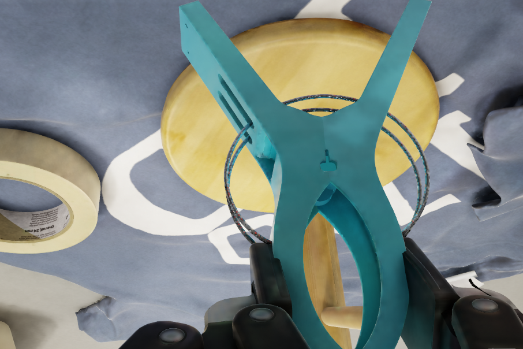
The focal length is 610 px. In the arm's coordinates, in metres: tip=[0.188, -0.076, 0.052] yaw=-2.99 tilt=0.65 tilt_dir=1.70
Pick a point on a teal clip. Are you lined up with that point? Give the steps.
Teal clip: pixel (311, 147)
Spot straight below the gripper: (320, 212)
Offset right in the picture ≈ -0.005 m
Offset up in the picture ≈ 0.022 m
Picture right, in the arm's axes = (cos(yaw), sin(yaw)) = (cos(-2.99), sin(-2.99)) = (-0.989, -0.151)
Picture up, in the arm's axes = (-sin(yaw), cos(yaw)) = (0.151, -0.989)
Move = offset right · picture right + offset up · picture up = -0.005 · (-0.989, -0.151) + 0.022 · (0.151, -0.989) = (0.008, -0.021) m
Target = tip + move = (0.188, -0.076) + (0.008, -0.021) = (0.196, -0.097) m
Length of the move = √(0.008² + (-0.021)²) = 0.022 m
Lined up (within 0.02 m)? 0.022 ≥ 0.02, so no
